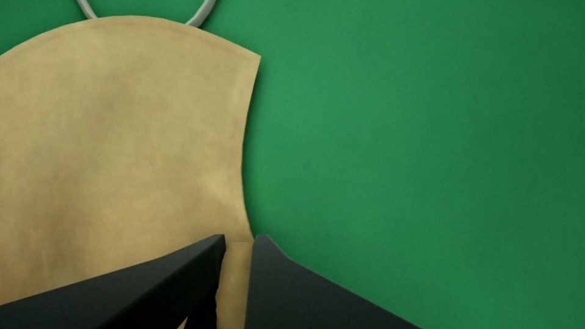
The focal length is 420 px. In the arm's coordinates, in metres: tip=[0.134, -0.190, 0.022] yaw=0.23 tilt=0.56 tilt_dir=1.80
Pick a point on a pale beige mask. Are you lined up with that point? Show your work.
Pale beige mask: at (201, 13)
Spot straight below the gripper: (245, 255)
Gap right in the image: about -0.014 m
Gap up in the image: about 0.074 m
Image right, in the arm's axes = (cos(yaw), sin(yaw)) = (cos(0.23), sin(0.23)) = (0.974, 0.228)
Image up, in the arm's axes = (-sin(yaw), cos(yaw)) = (-0.228, 0.974)
Move = gap right * image right + gap up * image up = -0.014 * (0.974, 0.228) + 0.074 * (-0.228, 0.974) = (-0.031, 0.069) m
Target = tip + move = (0.134, -0.190) + (-0.031, 0.069) = (0.103, -0.121) m
Length of the move = sqrt((-0.031)^2 + 0.069^2) = 0.076 m
Lined up (within 0.02 m)? 0.076 >= 0.02, so no
